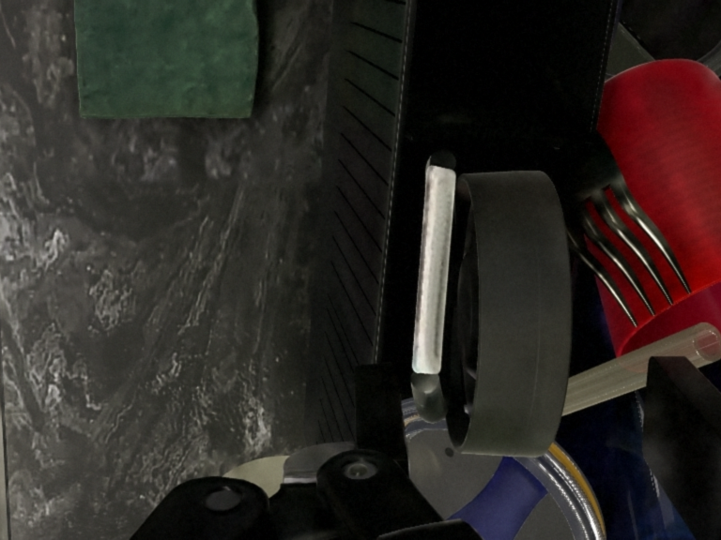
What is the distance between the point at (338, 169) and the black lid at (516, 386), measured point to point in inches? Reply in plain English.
My estimate is 5.7 in.

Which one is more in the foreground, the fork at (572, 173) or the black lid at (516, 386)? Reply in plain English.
the black lid

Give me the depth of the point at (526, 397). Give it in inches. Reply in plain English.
Close to 8.5 in.

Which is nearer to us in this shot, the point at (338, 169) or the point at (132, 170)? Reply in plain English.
The point at (338, 169), by the look of it.

